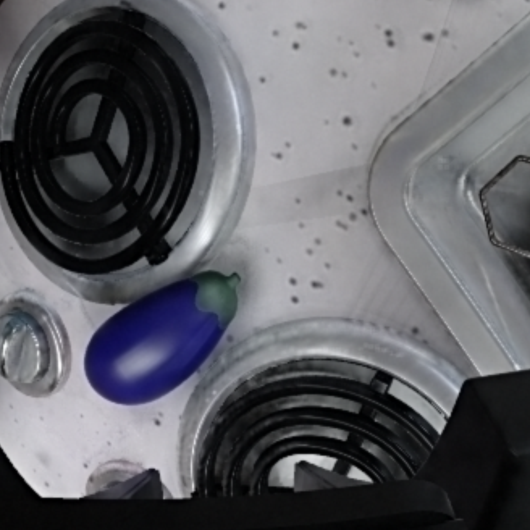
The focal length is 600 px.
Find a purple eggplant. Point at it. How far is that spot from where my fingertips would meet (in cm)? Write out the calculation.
Where the fingertips would meet: at (227, 477), depth ≈ 15.1 cm
Purple eggplant: at (130, 344), depth ≈ 20.4 cm
Forward = object depth - fingertip depth = 20.4 - 15.1 = 5.3 cm
Right of the fingertips ≈ -3.4 cm
Down from the fingertips ≈ -2.5 cm
Distance = sqrt(forward^2 + right^2 + down^2) = sqrt(5.3^2 + (-3.4)^2 + (-2.5)^2) = 6.8 cm
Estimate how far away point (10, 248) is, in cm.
27.9
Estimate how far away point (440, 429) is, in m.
0.183
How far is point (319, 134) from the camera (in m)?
0.205
